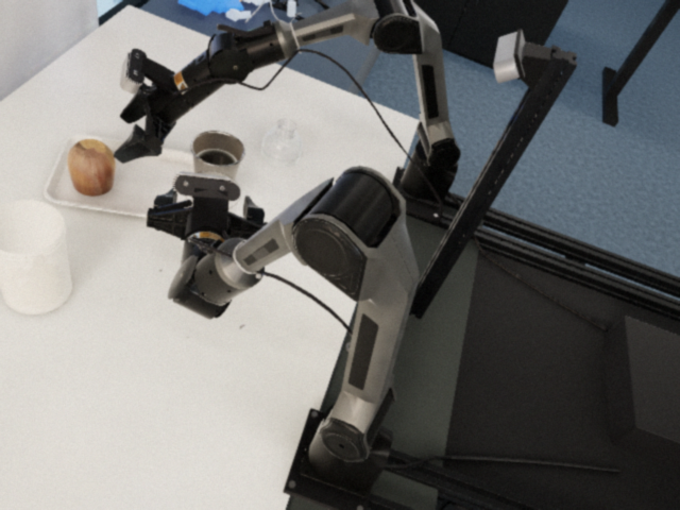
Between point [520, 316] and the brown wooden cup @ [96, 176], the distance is 79.2cm.
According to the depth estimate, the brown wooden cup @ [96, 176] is 97.3cm from the camera.
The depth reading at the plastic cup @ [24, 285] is 79.2cm.
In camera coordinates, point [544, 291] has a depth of 116.2cm.
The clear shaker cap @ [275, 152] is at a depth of 115.4cm.
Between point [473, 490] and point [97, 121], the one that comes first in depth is point [473, 490].
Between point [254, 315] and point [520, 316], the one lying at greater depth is point [520, 316].
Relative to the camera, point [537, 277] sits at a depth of 118.2cm.
